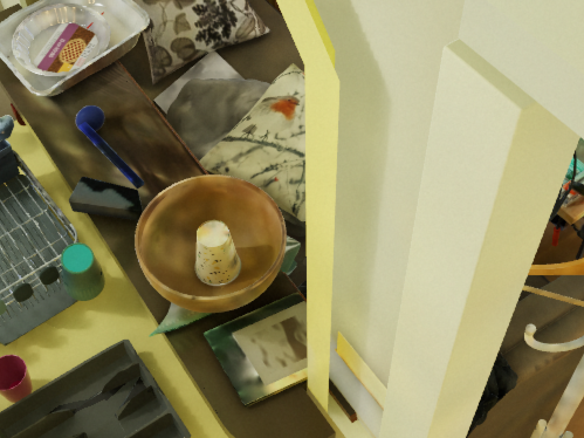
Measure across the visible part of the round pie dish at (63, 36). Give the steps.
Actual size ≈ 22.6 cm
Edge pixels: (17, 60), (102, 17)
Size in pixels = sqrt((102 - 17)^2 + (60 - 17)^2) = 95 px
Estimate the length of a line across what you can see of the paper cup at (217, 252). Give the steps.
Actual size ≈ 7.4 cm
Edge pixels: (196, 252), (236, 252)
Size in pixels = 236 - 196 = 40 px
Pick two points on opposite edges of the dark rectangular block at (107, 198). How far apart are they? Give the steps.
Actual size ≈ 14.6 cm
Edge pixels: (72, 193), (141, 203)
Size in pixels = sqrt((141 - 72)^2 + (203 - 193)^2) = 70 px
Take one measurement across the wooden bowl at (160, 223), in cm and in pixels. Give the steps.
Actual size ≈ 27.6 cm
Edge pixels: (134, 243), (286, 243)
Size in pixels = 286 - 134 = 152 px
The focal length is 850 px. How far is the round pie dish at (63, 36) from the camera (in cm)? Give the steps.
Depth = focal length * actual size / size in pixels = 850 * 22.6 / 95 = 202.2 cm
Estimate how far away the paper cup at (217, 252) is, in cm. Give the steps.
Depth = focal length * actual size / size in pixels = 850 * 7.4 / 40 = 157.2 cm
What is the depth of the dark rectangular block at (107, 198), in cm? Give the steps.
Depth = focal length * actual size / size in pixels = 850 * 14.6 / 70 = 177.3 cm
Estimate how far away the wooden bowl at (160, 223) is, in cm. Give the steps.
Depth = focal length * actual size / size in pixels = 850 * 27.6 / 152 = 154.3 cm
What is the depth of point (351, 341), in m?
1.31
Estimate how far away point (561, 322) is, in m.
1.95
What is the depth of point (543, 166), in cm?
68.1
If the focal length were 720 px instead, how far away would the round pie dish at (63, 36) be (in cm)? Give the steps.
Depth = focal length * actual size / size in pixels = 720 * 22.6 / 95 = 171.3 cm
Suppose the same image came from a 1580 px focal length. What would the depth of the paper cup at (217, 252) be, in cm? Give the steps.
Depth = focal length * actual size / size in pixels = 1580 * 7.4 / 40 = 292.3 cm
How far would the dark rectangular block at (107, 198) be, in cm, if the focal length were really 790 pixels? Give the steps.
Depth = focal length * actual size / size in pixels = 790 * 14.6 / 70 = 164.8 cm
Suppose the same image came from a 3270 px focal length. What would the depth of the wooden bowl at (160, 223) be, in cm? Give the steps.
Depth = focal length * actual size / size in pixels = 3270 * 27.6 / 152 = 593.8 cm
